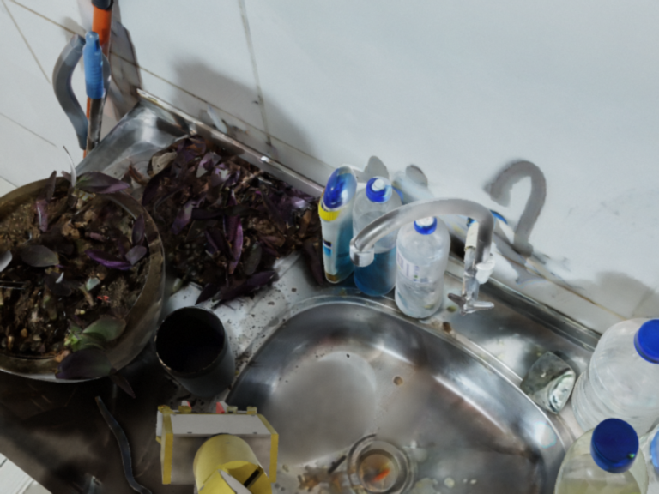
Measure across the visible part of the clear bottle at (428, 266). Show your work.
Actual size ≈ 6.0 cm
Edge pixels: (397, 266), (446, 267)
Apparent size = √((446 - 397)² + (267 - 266)²) = 49 px
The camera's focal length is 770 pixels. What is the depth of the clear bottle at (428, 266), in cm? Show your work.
Distance = focal length · actual size / apparent size = 770 · 6.0 / 49 = 94.3 cm
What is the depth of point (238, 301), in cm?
109.2
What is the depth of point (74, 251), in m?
0.986
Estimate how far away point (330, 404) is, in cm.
112.8
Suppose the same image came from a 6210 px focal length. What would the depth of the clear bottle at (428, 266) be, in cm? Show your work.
Distance = focal length · actual size / apparent size = 6210 · 6.0 / 49 = 760.4 cm
